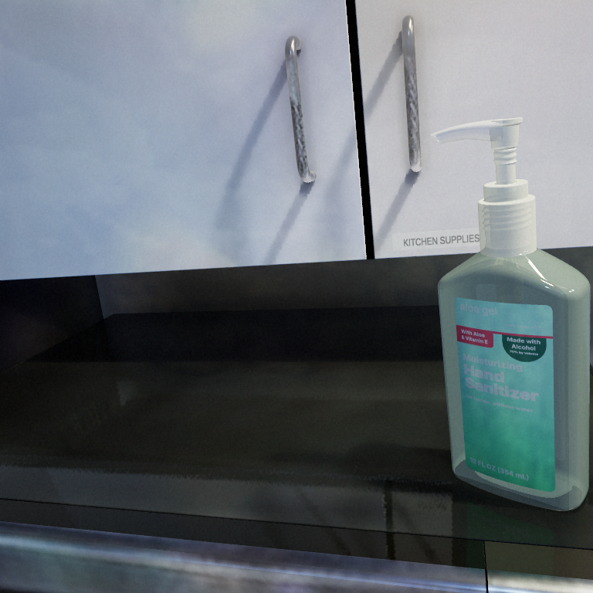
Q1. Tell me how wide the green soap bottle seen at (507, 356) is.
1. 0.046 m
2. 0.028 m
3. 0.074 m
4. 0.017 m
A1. 3

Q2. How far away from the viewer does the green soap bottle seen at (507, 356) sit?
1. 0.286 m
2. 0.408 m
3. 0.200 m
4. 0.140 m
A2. 1

